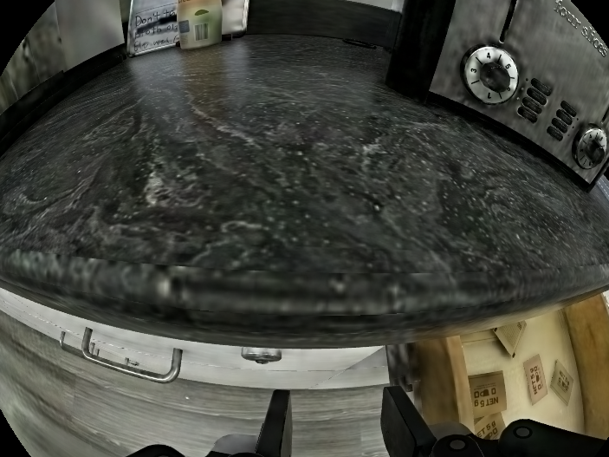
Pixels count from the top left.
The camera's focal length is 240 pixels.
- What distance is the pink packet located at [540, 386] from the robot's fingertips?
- 29.8 centimeters.
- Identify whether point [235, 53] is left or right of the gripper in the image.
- Left.
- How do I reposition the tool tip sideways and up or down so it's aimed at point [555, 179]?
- 21.1 centimeters to the right, 12.7 centimeters up.
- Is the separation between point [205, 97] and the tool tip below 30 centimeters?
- Yes.
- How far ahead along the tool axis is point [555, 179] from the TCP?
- 4.6 centimeters.
